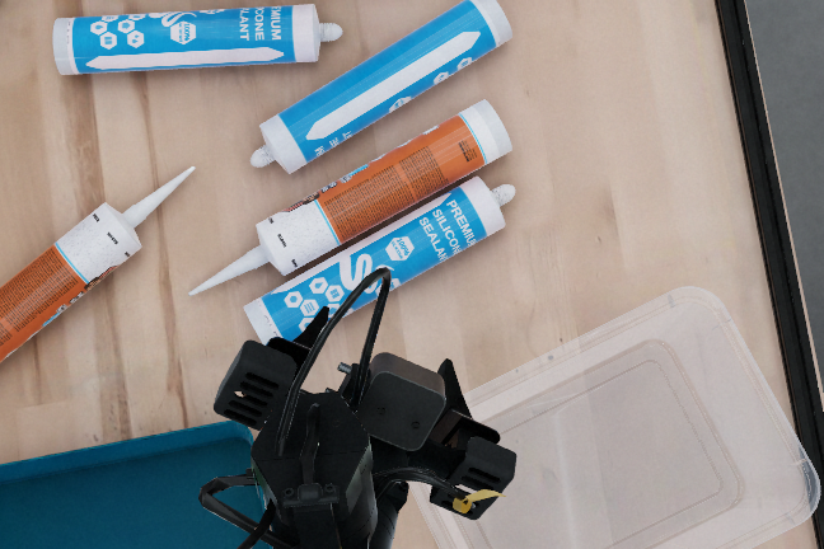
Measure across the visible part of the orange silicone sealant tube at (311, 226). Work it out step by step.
True size ≈ 29.2 cm
Endpoints: (188, 295), (502, 122)
Size in the image = √((502 - 188)² + (295 - 122)²) = 359 px
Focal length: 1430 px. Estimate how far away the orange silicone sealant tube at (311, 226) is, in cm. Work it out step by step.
Depth = focal length · true size / size in the image = 1430 · 29.2 / 359 = 116.3 cm
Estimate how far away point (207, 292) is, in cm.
119.8
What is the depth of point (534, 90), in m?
1.21
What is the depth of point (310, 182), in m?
1.21
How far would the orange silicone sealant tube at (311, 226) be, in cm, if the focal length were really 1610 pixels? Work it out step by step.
Depth = focal length · true size / size in the image = 1610 · 29.2 / 359 = 131.0 cm
